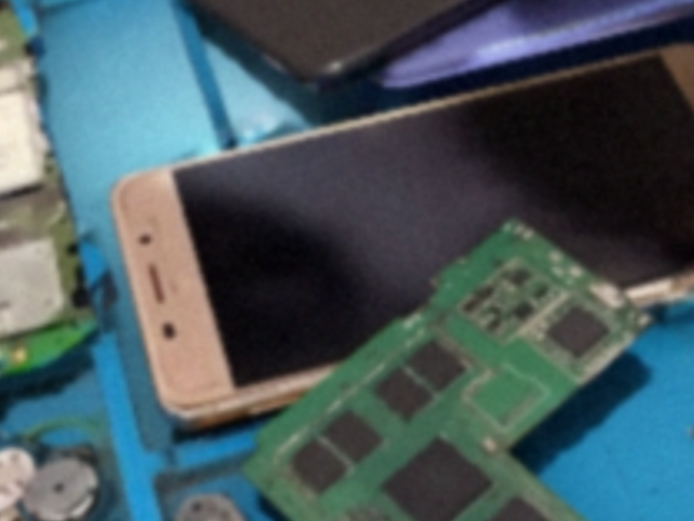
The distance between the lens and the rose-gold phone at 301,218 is 38.9cm.
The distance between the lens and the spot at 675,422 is 35.8cm.
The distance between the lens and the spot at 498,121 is 40.4cm.
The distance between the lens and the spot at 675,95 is 40.5cm.
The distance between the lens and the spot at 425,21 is 41.7cm.
